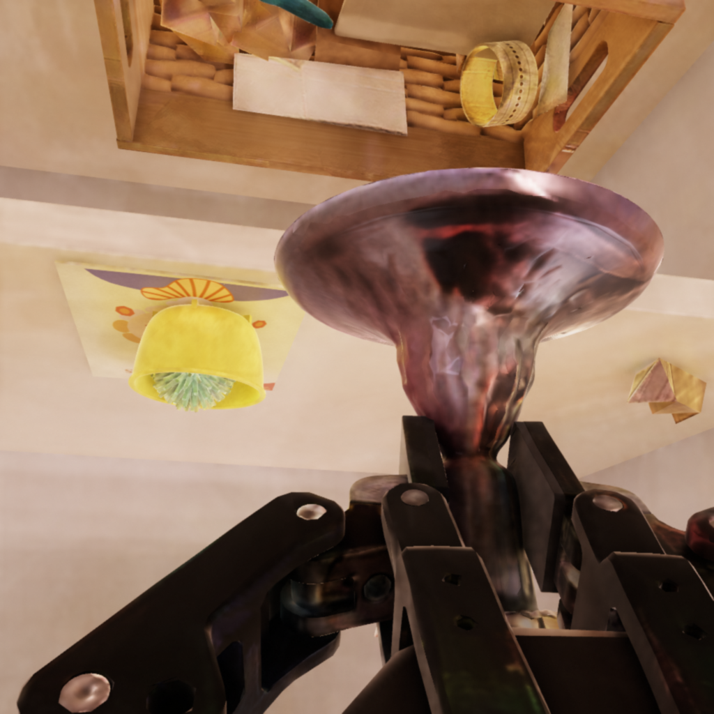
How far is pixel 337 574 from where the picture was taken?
0.120 metres

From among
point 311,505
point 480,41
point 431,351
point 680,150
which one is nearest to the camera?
point 311,505

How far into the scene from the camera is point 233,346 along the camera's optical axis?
30.8cm

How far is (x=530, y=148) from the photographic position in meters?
0.523

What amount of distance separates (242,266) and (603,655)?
22.4cm

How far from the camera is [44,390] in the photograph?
45.5cm

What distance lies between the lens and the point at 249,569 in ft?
0.344

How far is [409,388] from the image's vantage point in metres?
0.172

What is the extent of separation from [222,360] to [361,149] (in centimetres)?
25.9

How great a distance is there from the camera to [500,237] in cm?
14.8

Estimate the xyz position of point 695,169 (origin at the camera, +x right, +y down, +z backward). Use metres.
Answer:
(0.260, -0.144, -0.552)

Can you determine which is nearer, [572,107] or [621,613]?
[621,613]

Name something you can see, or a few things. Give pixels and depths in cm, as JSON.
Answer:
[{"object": "dark purple candle holder", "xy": [469, 236], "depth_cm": 14.8}, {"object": "yellow cup", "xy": [167, 349], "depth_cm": 30.0}, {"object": "tape roll", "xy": [523, 68], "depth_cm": 46.9}, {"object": "index card", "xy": [335, 86], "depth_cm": 50.3}]

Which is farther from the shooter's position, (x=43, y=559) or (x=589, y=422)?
(x=43, y=559)

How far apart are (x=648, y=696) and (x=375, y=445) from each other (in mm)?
491

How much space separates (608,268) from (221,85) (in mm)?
406

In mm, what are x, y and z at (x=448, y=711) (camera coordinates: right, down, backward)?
(10, 38, -76)

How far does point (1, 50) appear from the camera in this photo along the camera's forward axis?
567 mm
